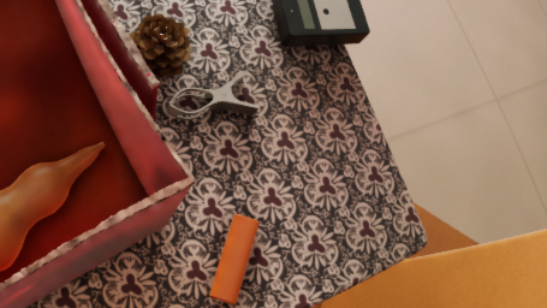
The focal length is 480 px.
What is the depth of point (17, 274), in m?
0.163
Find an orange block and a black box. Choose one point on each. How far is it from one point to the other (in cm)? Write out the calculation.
Orange block: pixel (225, 289), depth ≈ 30.8 cm
Black box: pixel (332, 17), depth ≈ 43.5 cm
Gap across the image ≈ 21.9 cm
Depth gap = 43.5 - 30.8 = 12.7 cm
Total distance = √(gap across the image² + depth gap²) = √(21.9² + 12.7²) = 25.3 cm
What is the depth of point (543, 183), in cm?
158.7
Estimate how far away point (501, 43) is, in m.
1.776
